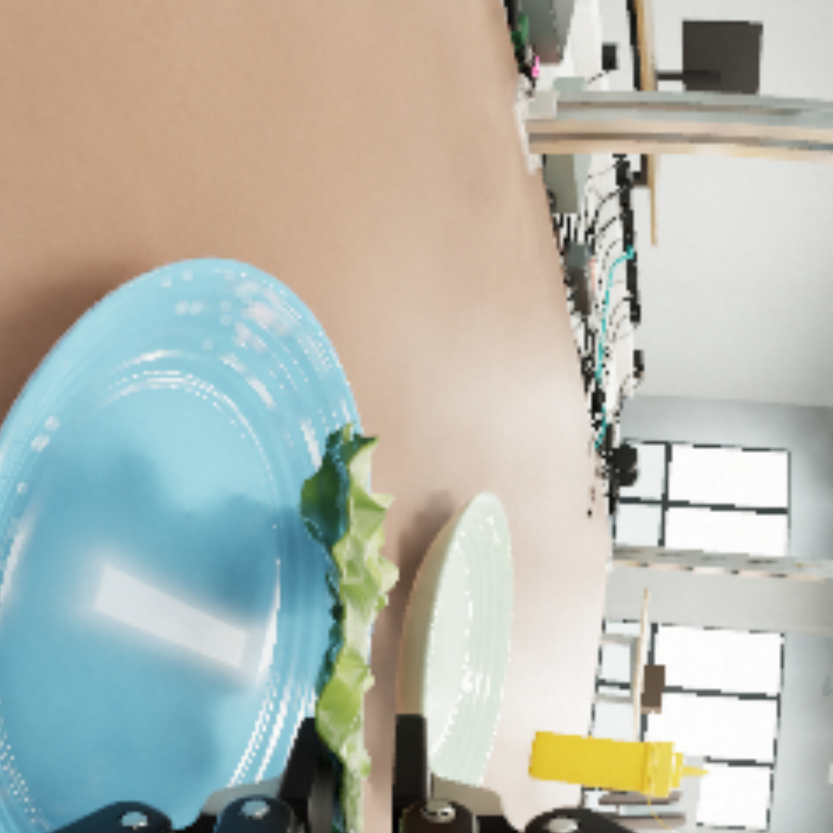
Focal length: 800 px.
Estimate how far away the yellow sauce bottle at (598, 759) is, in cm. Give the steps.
Real size ≈ 13.5 cm
Endpoints: (532, 752), (650, 766)
Size in pixels = √((650 - 532)² + (766 - 752)²) = 119 px
Depth = focal length × real size / size in pixels = 800 × 13.5 / 119 = 90.8 cm
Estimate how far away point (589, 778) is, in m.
0.86
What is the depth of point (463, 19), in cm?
43.5
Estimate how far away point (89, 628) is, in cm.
17.8
